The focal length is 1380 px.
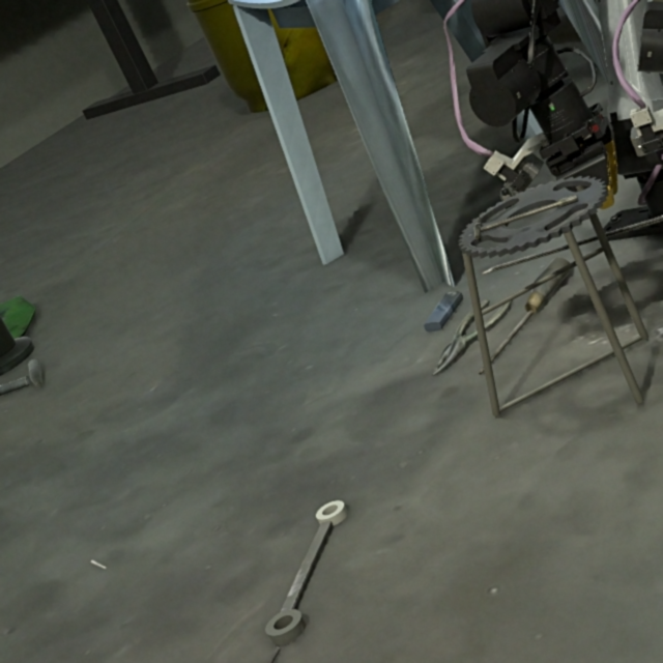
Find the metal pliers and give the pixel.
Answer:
[450,351]

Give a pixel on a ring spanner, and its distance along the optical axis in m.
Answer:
[283,635], 1.267 m

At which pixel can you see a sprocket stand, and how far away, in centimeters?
(530, 200), 143.1 centimeters

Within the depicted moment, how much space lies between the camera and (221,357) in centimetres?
202.3

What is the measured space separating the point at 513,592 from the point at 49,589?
62.3 centimetres

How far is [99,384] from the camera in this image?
7.050 ft

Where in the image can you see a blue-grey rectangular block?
[448, 301]

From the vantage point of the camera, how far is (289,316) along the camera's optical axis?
205.6cm

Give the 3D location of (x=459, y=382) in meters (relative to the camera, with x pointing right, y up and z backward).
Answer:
(0.148, -0.059, -1.606)

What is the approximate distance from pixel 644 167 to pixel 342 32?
0.43 metres

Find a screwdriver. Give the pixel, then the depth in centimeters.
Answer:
(538,296), 168.8 centimeters

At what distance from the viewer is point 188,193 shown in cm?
305.1

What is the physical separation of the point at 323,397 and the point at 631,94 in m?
0.53

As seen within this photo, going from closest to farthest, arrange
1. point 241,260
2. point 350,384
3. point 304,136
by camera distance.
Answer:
1. point 350,384
2. point 304,136
3. point 241,260

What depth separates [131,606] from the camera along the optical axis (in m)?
1.46

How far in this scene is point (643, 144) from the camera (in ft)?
4.94

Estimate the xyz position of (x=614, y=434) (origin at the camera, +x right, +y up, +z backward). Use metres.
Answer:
(0.277, -0.101, -1.353)

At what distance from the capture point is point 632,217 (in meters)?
1.80

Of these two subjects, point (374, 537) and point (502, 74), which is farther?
point (502, 74)

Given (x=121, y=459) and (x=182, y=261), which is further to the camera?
(x=182, y=261)

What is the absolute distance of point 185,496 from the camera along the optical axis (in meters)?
1.65

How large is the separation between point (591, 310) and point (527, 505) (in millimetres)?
392
